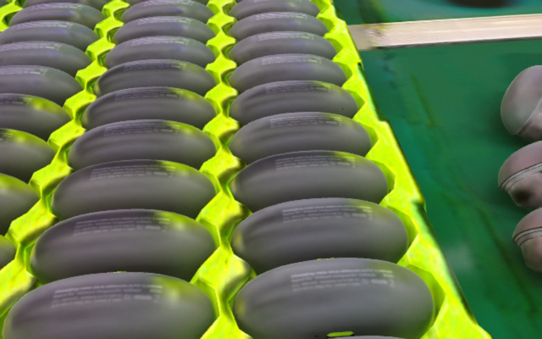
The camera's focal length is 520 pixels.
1. Please tell me the depth of point [344, 146] as seen from the camera. Give it in inches. Leave out the unit.
9.4
2. What's the z-distance of point [179, 169] from the camera? Give it in inches. Leave out the unit.
8.5
3. Tell me: point [307, 140] or point [58, 85], which is nearer the camera?
point [307, 140]
